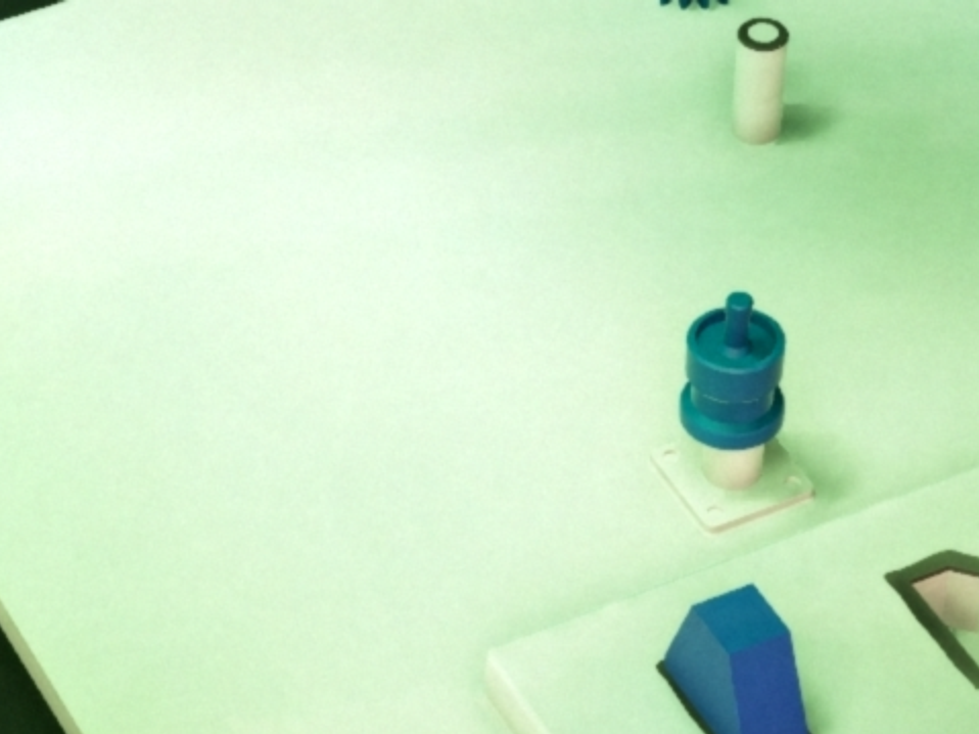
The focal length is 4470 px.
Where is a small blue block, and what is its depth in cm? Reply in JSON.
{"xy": [728, 681], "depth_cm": 57.2}
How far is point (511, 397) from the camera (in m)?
0.640
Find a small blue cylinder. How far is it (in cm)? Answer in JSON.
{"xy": [732, 360], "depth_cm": 61.0}
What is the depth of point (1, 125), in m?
0.683
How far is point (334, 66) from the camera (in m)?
0.694
